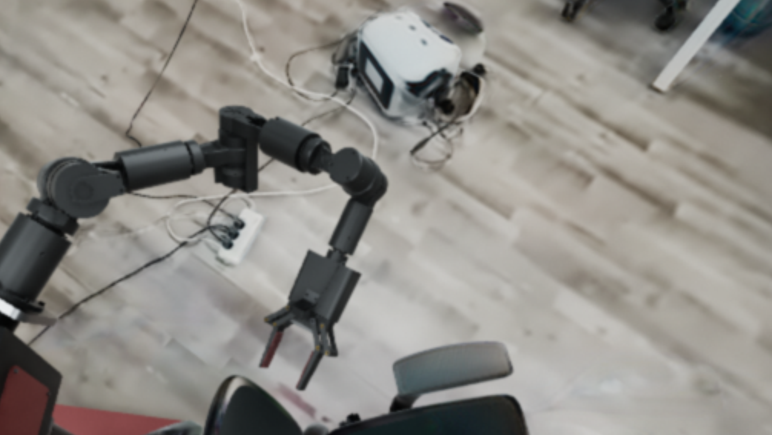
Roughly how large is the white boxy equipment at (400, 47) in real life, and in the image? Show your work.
Actual span ≈ 34.9 cm
Endpoints: (380, 16), (433, 96)
Apparent span = sqrt((433 - 380)^2 + (96 - 16)^2) = 96 px
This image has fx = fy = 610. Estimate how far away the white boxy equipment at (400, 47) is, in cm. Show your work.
Distance from the camera = focal length * actual span / apparent span = 610 * 34.9 / 96 = 221.8 cm
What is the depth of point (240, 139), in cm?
116.1
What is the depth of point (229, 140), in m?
1.163
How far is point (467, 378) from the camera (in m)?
1.268
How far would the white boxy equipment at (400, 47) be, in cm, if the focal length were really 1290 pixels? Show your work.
Distance from the camera = focal length * actual span / apparent span = 1290 * 34.9 / 96 = 469.0 cm
